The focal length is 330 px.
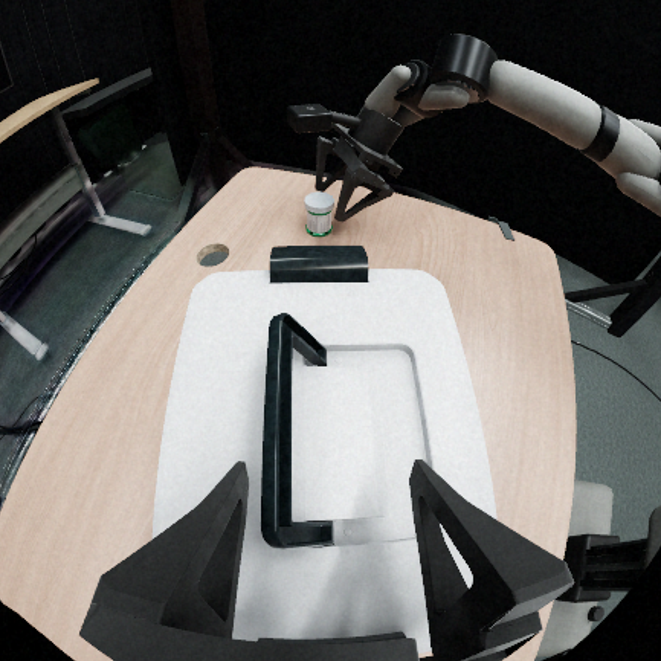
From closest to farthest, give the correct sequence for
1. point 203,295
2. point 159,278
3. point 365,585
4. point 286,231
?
point 365,585 → point 203,295 → point 159,278 → point 286,231

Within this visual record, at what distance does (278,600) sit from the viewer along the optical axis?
0.366 ft

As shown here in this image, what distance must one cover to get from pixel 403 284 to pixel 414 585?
0.18 m

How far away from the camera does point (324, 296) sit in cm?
20.8

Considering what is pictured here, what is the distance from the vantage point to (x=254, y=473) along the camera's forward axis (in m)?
0.15

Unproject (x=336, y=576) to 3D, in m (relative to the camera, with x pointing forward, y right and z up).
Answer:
(0.120, 0.004, -0.110)

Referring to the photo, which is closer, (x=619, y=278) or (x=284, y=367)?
(x=284, y=367)

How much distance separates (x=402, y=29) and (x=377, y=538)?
1.31 meters

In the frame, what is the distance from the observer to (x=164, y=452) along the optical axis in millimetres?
148

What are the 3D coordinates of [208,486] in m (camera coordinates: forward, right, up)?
(0.140, -0.059, -0.076)

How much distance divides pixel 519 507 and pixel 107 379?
0.47 m

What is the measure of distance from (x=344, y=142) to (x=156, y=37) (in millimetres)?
1247

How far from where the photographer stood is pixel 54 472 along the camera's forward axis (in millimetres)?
248

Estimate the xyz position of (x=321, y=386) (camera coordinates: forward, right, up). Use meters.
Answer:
(0.175, -0.005, -0.030)

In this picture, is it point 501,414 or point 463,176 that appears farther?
point 463,176

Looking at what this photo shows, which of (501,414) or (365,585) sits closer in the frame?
(365,585)

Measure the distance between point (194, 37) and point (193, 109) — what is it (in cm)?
33.7

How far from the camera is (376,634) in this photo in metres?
0.10

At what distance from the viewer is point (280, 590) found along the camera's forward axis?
0.12m

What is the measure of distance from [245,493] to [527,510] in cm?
29.7

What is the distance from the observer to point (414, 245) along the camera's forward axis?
1.507 feet

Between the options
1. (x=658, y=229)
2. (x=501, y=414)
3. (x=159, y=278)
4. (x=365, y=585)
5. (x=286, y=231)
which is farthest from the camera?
(x=658, y=229)

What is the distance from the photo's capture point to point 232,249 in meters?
0.44
